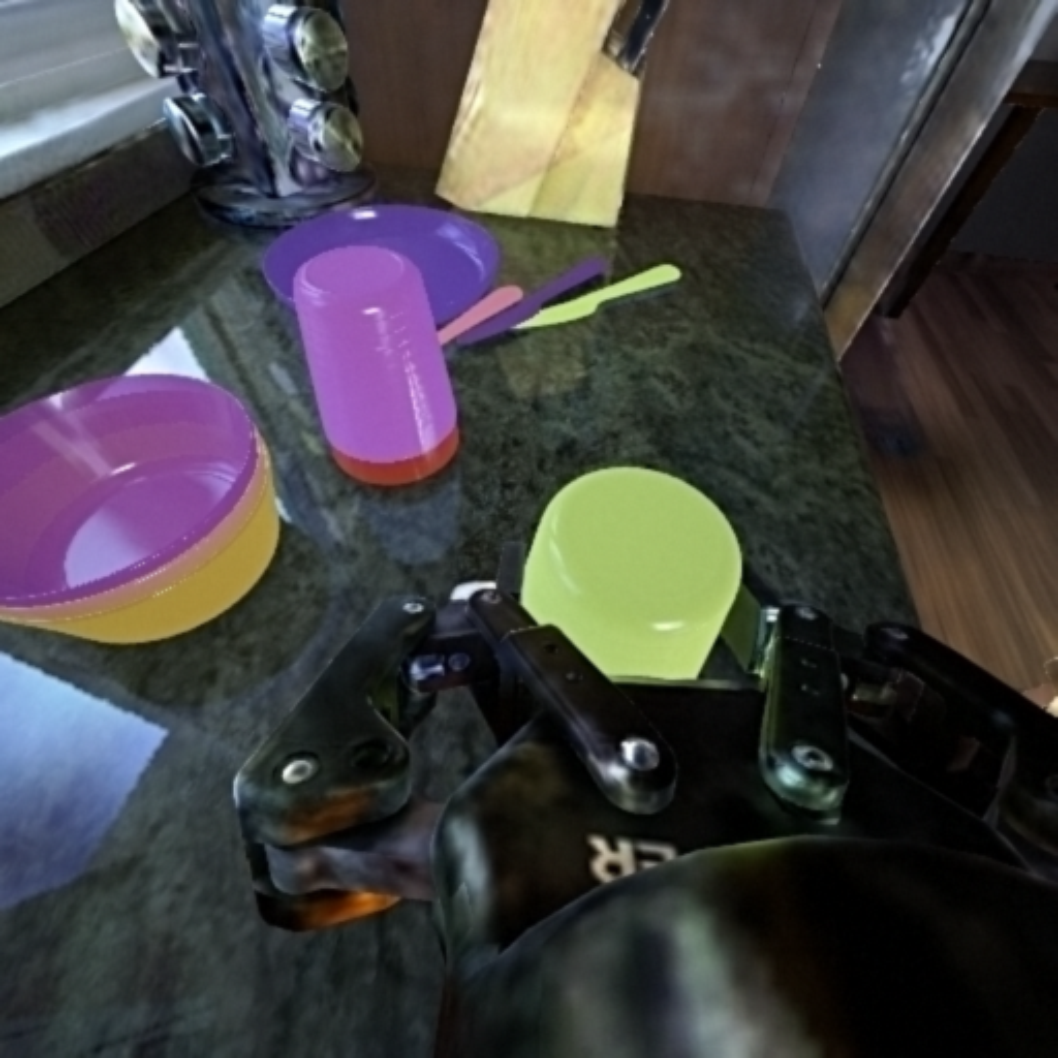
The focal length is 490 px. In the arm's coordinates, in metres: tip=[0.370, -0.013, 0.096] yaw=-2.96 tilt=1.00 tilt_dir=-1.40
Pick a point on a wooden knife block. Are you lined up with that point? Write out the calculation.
Wooden knife block: pixel (558, 73)
Going straight down, the gripper lands at: (587, 645)
Offset right in the picture ≈ -0.026 m
Offset up in the picture ≈ 0.442 m
Picture right, in the arm's axes = (cos(yaw), sin(yaw)) = (cos(-2.96), sin(-2.96)) = (-0.984, -0.181)
Picture up, in the arm's axes = (-sin(yaw), cos(yaw)) = (0.181, -0.984)
Move = offset right × picture right + offset up × picture up = -0.026 × (-0.984, -0.181) + 0.442 × (0.181, -0.984) = (0.106, -0.430) m
Goal = tip + move = (0.370, -0.013) + (0.106, -0.430) = (0.476, -0.443) m
Distance to move = √(0.106² + (-0.430)²) = 0.443 m
Lined up (within 0.02 m)? 0.443 ≥ 0.02, so no
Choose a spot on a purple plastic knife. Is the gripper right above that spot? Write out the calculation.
Purple plastic knife: pixel (490, 329)
Going straight down, the gripper lands at: (587, 645)
Offset right in the picture ≈ -0.066 m
Offset up in the picture ≈ 0.243 m
Picture right, in the arm's axes = (cos(yaw), sin(yaw)) = (cos(-2.96), sin(-2.96)) = (-0.984, -0.181)
Picture up, in the arm's axes = (-sin(yaw), cos(yaw)) = (0.181, -0.984)
Move = offset right × picture right + offset up × picture up = -0.066 × (-0.984, -0.181) + 0.243 × (0.181, -0.984) = (0.109, -0.227) m
Goal = tip + move = (0.370, -0.013) + (0.109, -0.227) = (0.479, -0.240) m
Distance to move = √(0.109² + (-0.227)²) = 0.252 m
Lined up (within 0.02 m)? 0.252 ≥ 0.02, so no
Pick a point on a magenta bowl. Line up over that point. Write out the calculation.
Magenta bowl: pixel (108, 492)
Going straight down, the gripper lands at: (587, 645)
Offset right in the picture ≈ -0.240 m
Offset up in the picture ≈ 0.058 m
Picture right, in the arm's axes = (cos(yaw), sin(yaw)) = (cos(-2.96), sin(-2.96)) = (-0.984, -0.181)
Picture up, in the arm's axes = (-sin(yaw), cos(yaw)) = (0.181, -0.984)
Move = offset right × picture right + offset up × picture up = -0.240 × (-0.984, -0.181) + 0.058 × (0.181, -0.984) = (0.247, -0.014) m
Goal = tip + move = (0.370, -0.013) + (0.247, -0.014) = (0.617, -0.027) m
Distance to move = √(0.247² + (-0.014)²) = 0.247 m
Already lined up (within 0.02 m)? 0.247 ≥ 0.02, so no
